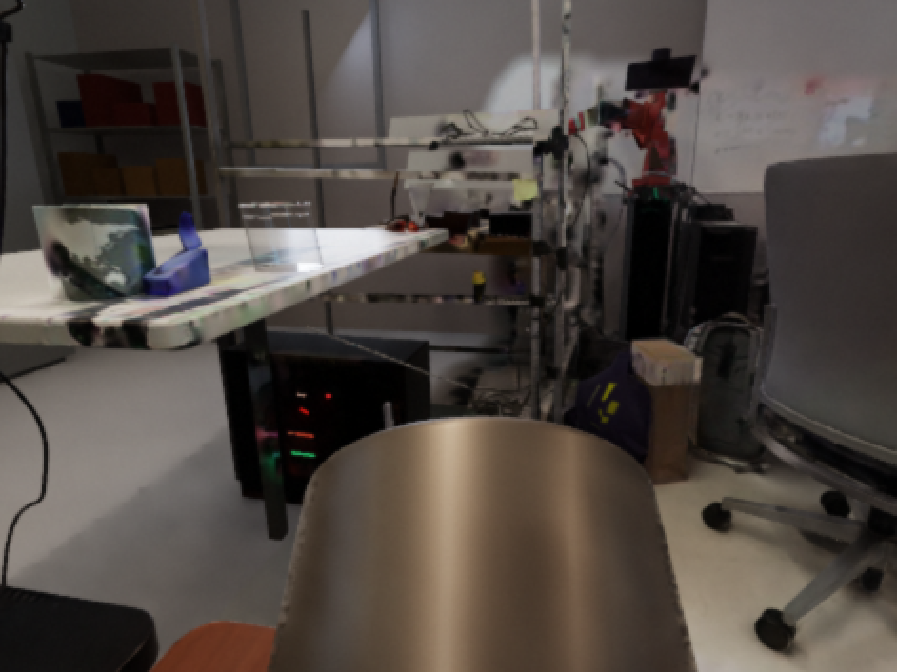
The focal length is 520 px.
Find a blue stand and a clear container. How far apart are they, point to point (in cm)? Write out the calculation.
Blue stand: at (187, 276), depth ≈ 63.3 cm
Clear container: at (279, 238), depth ≈ 75.7 cm
Difference in the image plane ≈ 9.5 cm
Depth difference = 75.7 - 63.3 = 12.4 cm
Distance = √(difference in the image plane² + depth difference²) = √(9.5² + 12.4²) = 15.6 cm
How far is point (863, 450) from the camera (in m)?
0.962
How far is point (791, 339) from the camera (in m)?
1.116
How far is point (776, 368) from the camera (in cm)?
116.4
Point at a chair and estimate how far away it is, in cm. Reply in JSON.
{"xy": [882, 326], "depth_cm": 92.4}
